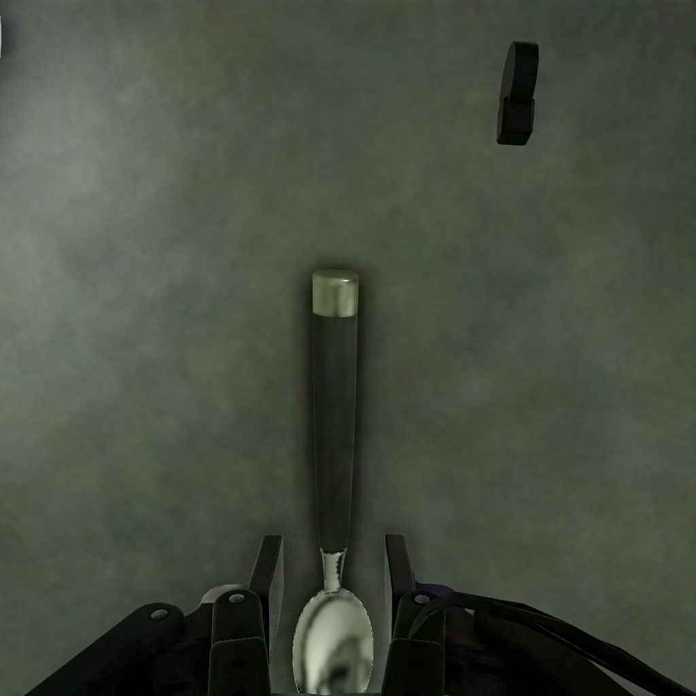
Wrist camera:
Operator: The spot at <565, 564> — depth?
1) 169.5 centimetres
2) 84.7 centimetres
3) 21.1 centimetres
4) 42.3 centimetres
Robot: 3
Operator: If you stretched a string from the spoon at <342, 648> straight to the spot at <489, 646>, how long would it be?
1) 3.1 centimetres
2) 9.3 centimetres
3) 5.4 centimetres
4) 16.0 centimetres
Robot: 2
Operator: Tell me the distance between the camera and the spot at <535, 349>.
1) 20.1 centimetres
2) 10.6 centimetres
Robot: 1
